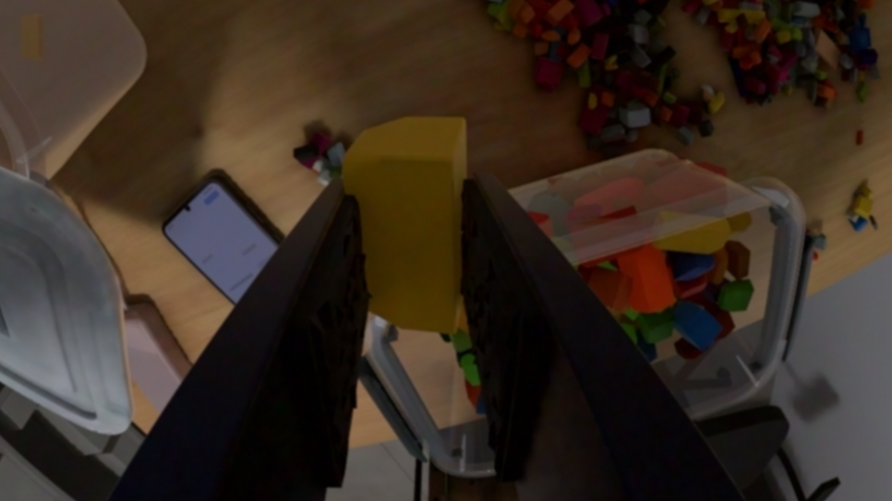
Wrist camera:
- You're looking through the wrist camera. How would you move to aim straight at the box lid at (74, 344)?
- 182 mm left, then 90 mm down.
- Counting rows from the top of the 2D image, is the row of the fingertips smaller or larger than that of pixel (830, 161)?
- Larger.
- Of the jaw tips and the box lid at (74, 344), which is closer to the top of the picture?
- The jaw tips.
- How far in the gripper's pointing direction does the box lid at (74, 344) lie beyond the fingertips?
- 77 mm.
